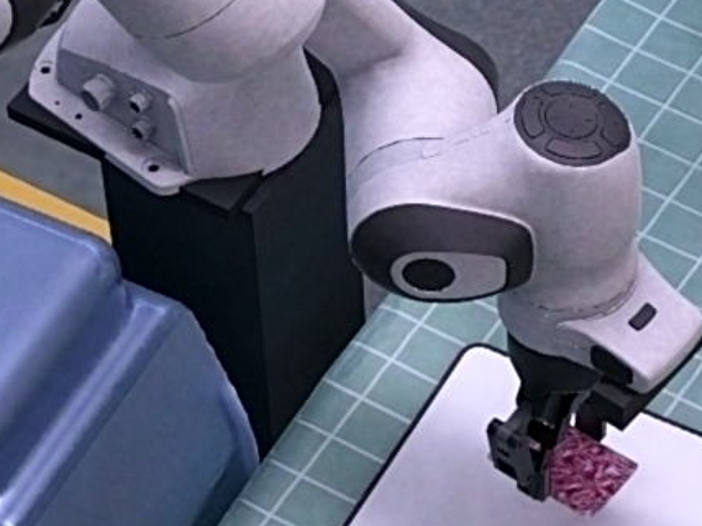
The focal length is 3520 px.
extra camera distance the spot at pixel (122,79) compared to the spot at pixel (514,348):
0.34 meters
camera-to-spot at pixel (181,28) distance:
1.95 meters
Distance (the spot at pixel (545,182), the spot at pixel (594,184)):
0.03 meters
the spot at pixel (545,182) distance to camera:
2.09 meters
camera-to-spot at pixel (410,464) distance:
2.44 meters
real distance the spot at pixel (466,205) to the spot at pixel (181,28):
0.24 meters
